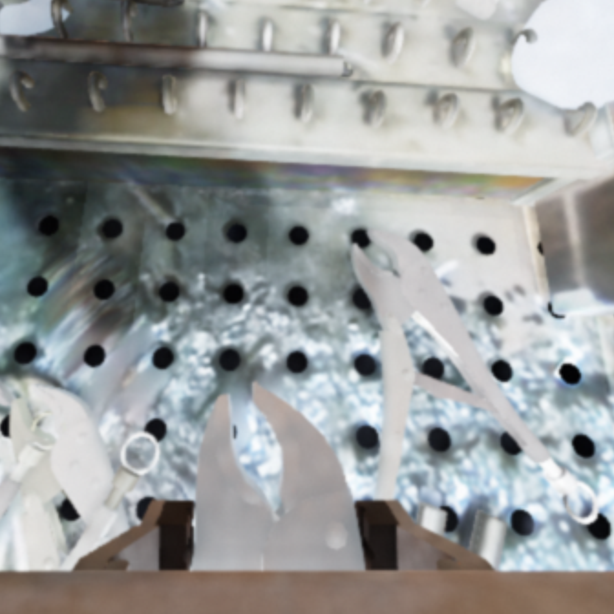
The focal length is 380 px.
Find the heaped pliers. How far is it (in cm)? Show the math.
Location: (86, 468)
Edge pixels: (21, 480), (111, 467)
Size in pixels = sqrt((111 - 21)^2 + (480 - 467)^2) = 91 px
Actual size ≈ 5.8 cm
Distance from the camera = focal length * actual size / size in pixels = 380 * 5.8 / 91 = 24.2 cm
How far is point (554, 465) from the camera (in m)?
0.264
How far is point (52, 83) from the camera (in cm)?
25.1
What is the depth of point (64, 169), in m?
0.301
